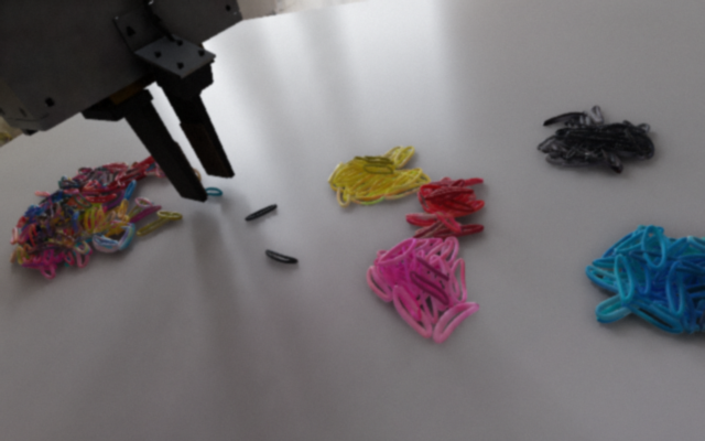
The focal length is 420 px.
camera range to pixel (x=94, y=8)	21.3 cm
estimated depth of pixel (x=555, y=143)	26.5 cm
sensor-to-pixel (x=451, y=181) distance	25.6 cm
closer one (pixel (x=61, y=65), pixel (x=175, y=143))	pixel (x=61, y=65)
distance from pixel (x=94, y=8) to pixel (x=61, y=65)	3.5 cm
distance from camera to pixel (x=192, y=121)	29.3 cm
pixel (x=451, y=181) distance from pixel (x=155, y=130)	18.3 cm
